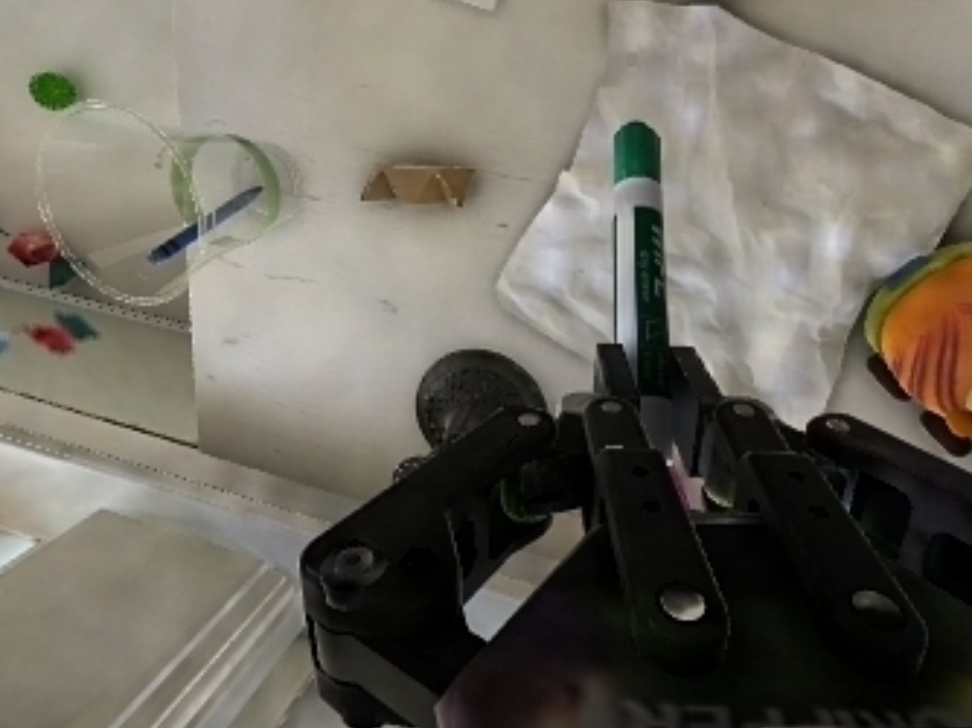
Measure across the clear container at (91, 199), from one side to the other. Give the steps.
Real span: about 8.9 cm
Edges: (137, 302), (180, 128)
Span in pixels = sqrt((180 - 137)^2 + (302 - 128)^2) = 179 px
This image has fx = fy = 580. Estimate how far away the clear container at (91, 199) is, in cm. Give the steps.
Depth = focal length * real span / span in pixels = 580 * 8.9 / 179 = 28.8 cm
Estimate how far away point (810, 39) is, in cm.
28.2
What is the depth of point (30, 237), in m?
0.691
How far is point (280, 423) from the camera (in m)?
0.435
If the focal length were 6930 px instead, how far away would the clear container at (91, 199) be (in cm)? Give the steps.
Depth = focal length * real span / span in pixels = 6930 * 8.9 / 179 = 344.6 cm
